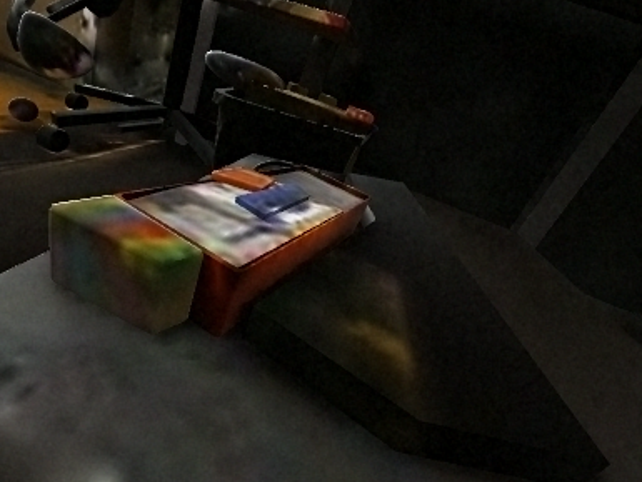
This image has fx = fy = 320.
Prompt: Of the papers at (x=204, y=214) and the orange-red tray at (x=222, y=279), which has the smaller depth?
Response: The orange-red tray.

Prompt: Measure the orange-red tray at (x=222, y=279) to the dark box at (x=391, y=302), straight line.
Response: 15.8 centimetres.

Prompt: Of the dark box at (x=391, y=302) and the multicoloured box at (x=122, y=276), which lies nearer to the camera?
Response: The multicoloured box.

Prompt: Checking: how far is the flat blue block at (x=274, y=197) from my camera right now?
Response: 30.8 centimetres.

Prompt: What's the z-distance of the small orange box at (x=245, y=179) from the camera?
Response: 31.3 centimetres.

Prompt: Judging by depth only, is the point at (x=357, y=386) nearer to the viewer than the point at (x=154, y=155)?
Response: Yes.

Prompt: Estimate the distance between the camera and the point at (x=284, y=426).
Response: 19.7 centimetres.

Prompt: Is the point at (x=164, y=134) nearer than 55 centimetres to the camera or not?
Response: No.

